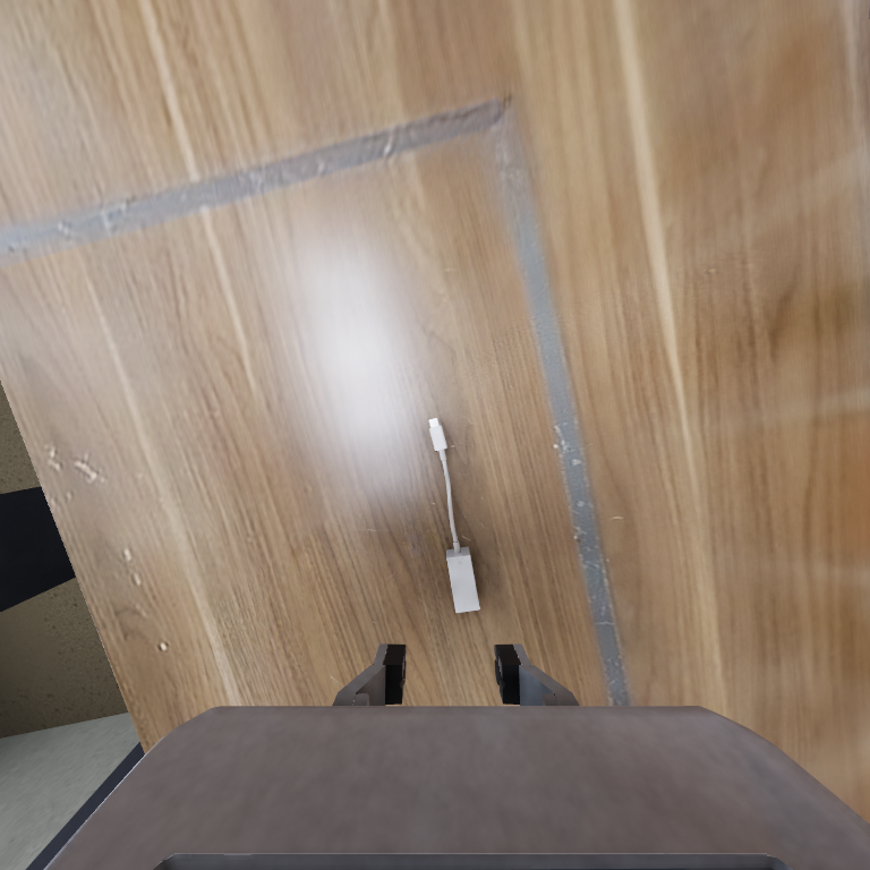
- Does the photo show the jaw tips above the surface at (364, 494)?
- Nope.
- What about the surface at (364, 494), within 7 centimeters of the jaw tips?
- nope
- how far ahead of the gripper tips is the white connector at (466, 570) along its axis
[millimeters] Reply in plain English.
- To be level with the white connector at (466, 570), the gripper must still advance 72 millimeters.
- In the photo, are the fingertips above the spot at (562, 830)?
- Yep.
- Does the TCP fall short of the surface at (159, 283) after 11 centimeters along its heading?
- nope
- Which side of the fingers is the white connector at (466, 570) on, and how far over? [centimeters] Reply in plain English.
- The off-center distance of the white connector at (466, 570) from the gripper centerline is 1.8 centimeters right.
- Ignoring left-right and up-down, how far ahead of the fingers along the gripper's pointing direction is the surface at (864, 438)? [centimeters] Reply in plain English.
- In the pointing direction, the distance still to close between the jaws and the surface at (864, 438) is 6.6 centimeters.
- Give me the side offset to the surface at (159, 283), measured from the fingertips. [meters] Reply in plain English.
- The side offset from the fingertips to the surface at (159, 283) works out to 0.232 meters left.
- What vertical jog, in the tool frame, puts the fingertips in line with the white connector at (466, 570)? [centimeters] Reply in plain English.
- The up/down move of the end effector in its own frame that lines it up with the white connector at (466, 570) is 1.6 centimeters up.
